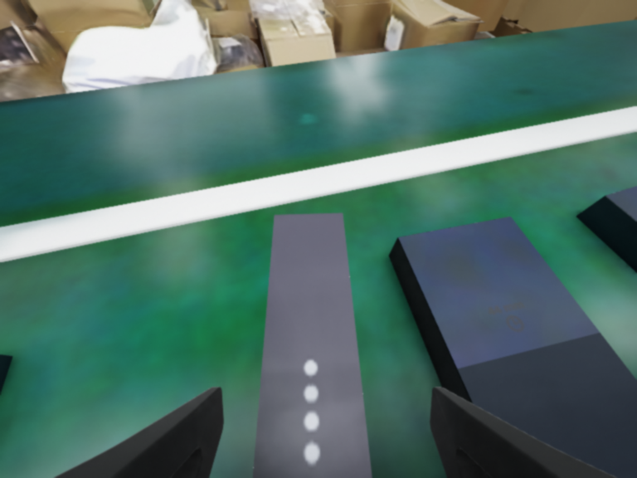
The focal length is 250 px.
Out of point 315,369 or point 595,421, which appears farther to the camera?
point 595,421

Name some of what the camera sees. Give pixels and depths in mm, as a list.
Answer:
- dark grey box (314, 311): 100 mm

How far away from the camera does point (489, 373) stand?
0.523 feet

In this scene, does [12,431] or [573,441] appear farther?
[12,431]

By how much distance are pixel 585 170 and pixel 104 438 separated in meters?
0.527

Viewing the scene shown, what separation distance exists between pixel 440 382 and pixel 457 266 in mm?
87

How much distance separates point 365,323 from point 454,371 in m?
0.069

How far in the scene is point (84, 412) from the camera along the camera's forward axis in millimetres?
175

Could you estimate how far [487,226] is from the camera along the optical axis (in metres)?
0.219

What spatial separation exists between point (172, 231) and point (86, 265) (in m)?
0.078

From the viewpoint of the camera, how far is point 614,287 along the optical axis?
0.224 meters

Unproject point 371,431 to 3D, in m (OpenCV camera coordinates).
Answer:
(0.035, 0.129, 0.170)

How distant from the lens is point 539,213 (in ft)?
0.878

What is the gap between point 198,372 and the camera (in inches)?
7.42

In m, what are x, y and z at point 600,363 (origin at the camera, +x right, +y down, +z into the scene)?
(0.181, 0.080, 0.162)

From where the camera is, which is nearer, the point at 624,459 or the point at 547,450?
the point at 547,450

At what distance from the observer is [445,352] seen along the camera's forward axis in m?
0.170

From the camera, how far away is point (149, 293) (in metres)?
0.221
